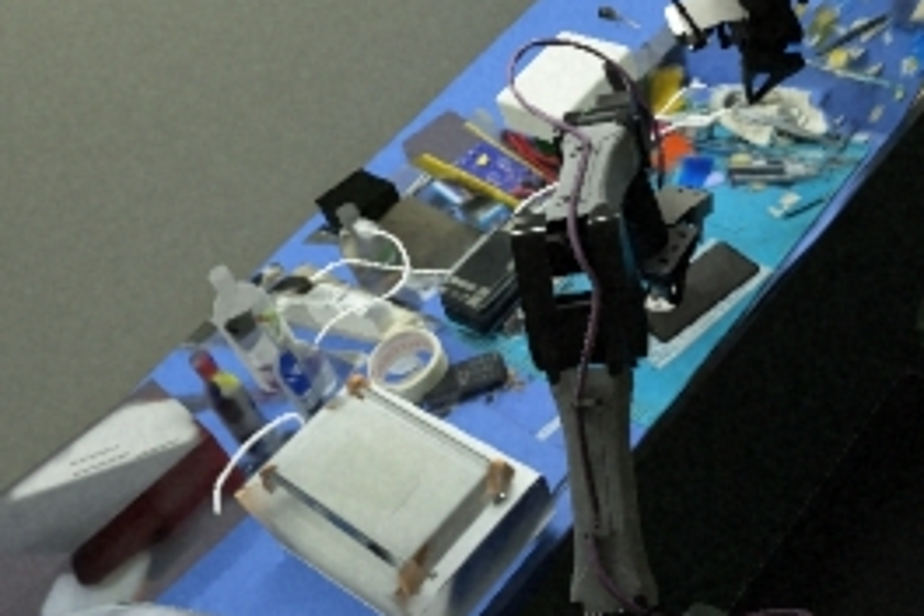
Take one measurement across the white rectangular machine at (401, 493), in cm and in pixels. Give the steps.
True span ~ 19.2 cm
Opposite edges: (339, 585), (450, 423)
Span in the image = sqrt((450 - 339)**2 + (585 - 423)**2) = 196 px
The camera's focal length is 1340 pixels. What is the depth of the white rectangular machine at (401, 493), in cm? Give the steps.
Distance from the camera = focal length * true span / span in the image = 1340 * 19.2 / 196 = 131.3 cm
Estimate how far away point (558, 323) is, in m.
1.086
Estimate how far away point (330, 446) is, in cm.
135.6
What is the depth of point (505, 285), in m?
1.535
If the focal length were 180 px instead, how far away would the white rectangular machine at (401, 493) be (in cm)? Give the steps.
Distance from the camera = focal length * true span / span in the image = 180 * 19.2 / 196 = 17.6 cm
